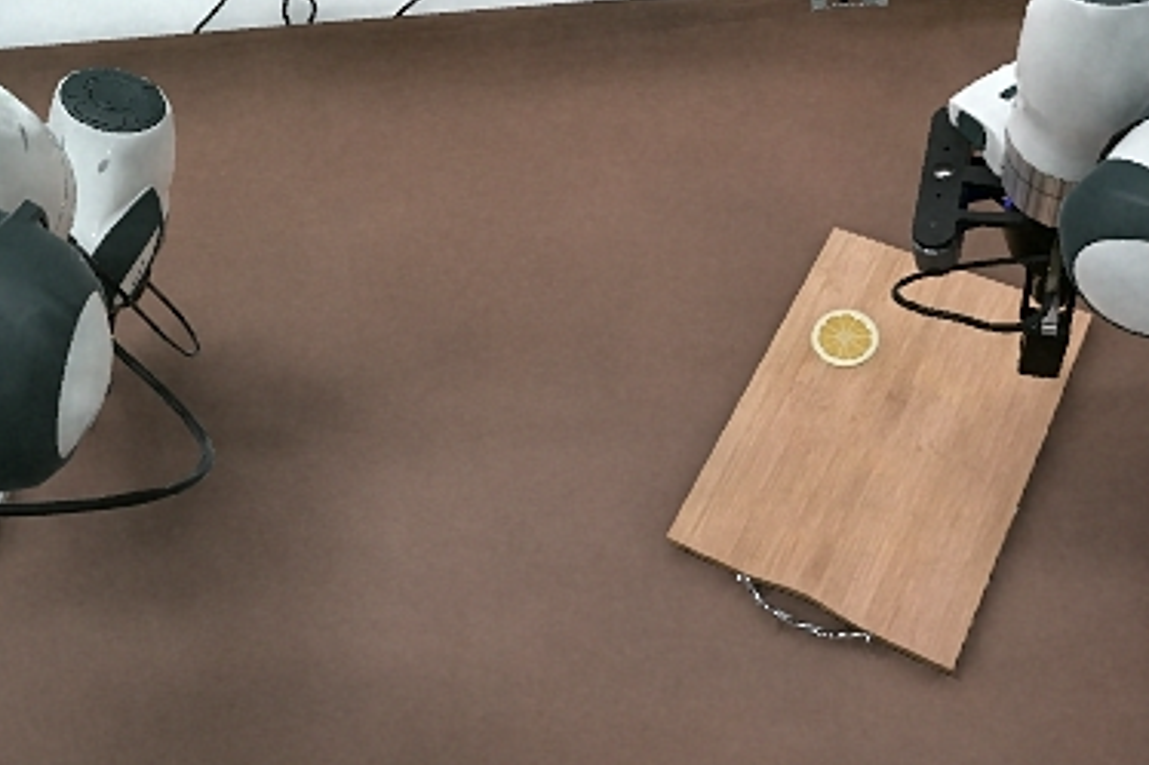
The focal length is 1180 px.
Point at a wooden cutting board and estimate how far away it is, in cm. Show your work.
Position in the image: (913, 536)
Opposite edges: (744, 393), (1019, 501)
Apparent size = √((1019 - 744)² + (501 - 393)²) = 295 px
Real size ≈ 23.8 cm
Depth = focal length × real size / apparent size = 1180 × 23.8 / 295 = 95.2 cm
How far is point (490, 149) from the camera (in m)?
1.231
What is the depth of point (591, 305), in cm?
110.2
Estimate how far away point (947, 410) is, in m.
0.976
